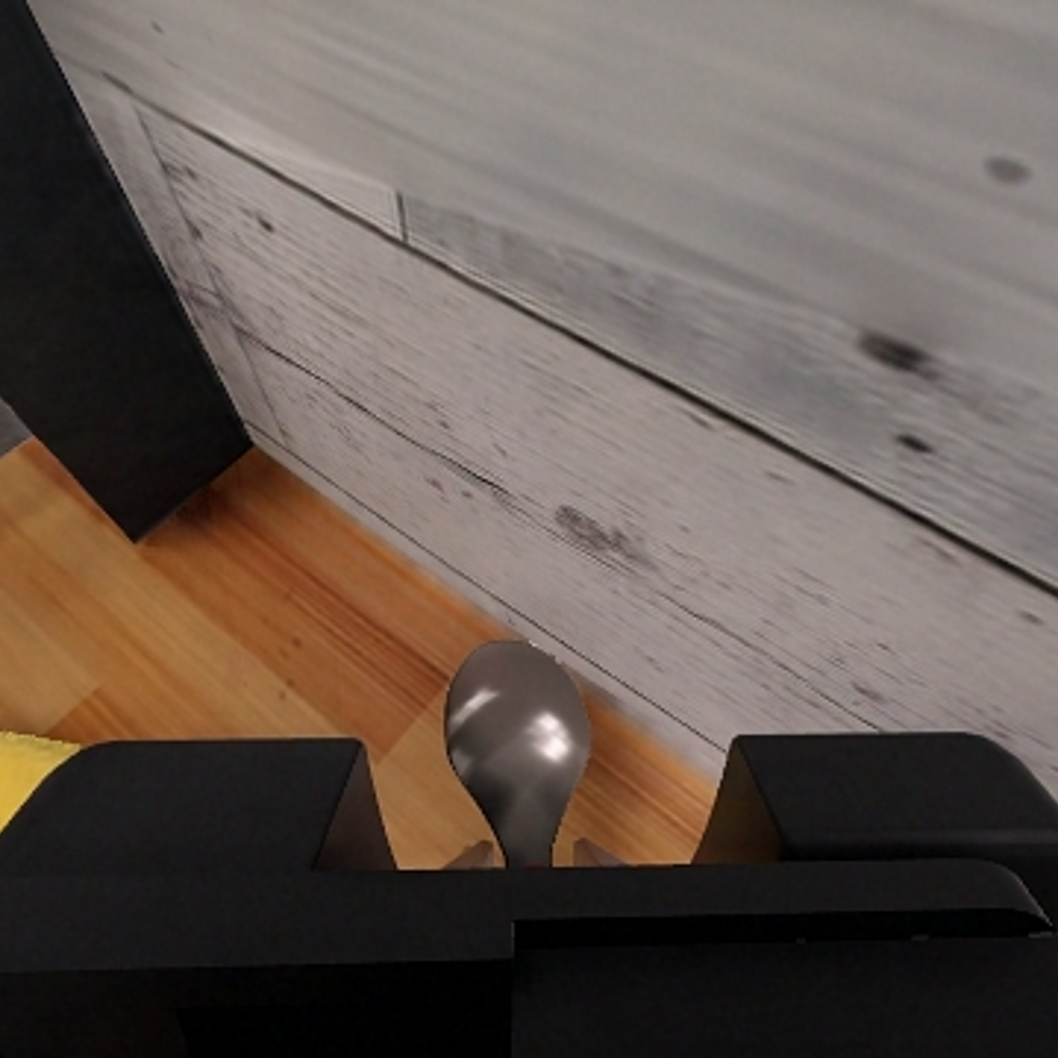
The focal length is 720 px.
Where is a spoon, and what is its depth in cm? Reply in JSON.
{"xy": [533, 777], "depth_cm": 14.9}
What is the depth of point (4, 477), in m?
0.228
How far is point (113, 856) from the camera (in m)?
0.039
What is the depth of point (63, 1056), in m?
0.035
